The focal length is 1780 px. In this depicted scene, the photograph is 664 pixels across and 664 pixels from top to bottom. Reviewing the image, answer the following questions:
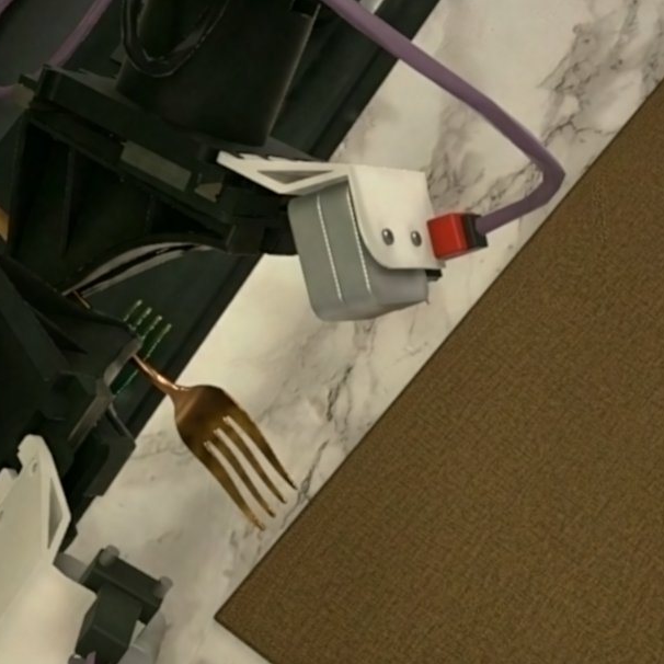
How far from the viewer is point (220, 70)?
0.600m

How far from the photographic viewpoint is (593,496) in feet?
2.699

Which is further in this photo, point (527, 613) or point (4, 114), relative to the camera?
point (4, 114)

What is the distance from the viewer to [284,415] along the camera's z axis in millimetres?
833

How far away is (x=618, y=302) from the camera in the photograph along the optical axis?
2.855 ft

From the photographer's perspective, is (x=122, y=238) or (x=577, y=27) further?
(x=577, y=27)

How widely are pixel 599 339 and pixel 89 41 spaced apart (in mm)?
305

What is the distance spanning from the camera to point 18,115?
0.899m

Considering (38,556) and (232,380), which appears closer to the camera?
(38,556)

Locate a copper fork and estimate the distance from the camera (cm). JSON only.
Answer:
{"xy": [192, 403], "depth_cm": 64.6}

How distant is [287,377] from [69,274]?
0.209 metres

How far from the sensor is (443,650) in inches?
30.90

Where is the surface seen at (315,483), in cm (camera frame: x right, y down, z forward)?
(-0.8, 7.0, 81.9)

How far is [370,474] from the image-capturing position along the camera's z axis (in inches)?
32.29

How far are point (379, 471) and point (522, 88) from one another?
0.233 meters

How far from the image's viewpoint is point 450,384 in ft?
2.769

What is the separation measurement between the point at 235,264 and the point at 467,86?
391 millimetres

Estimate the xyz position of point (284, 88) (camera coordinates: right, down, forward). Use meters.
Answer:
(-0.017, -0.085, 0.621)
